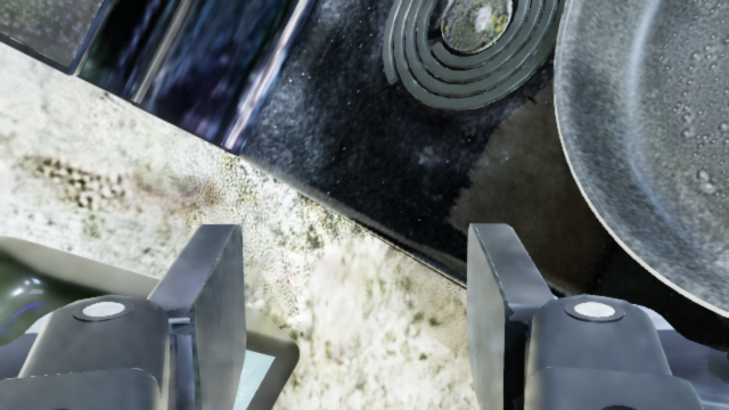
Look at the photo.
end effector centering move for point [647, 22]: Right: 14.6 centimeters and up: 3.6 centimeters.
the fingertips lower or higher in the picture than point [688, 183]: Lower.
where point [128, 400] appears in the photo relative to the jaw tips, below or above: Below.
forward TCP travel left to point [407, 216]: 36.3 centimeters.
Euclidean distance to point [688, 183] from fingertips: 30.1 centimeters.
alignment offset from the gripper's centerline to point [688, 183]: Right: 15.3 centimeters and down: 3.7 centimeters.
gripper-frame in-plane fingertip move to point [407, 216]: Right: 2.7 centimeters and down: 8.0 centimeters.
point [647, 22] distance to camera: 42.3 centimeters.
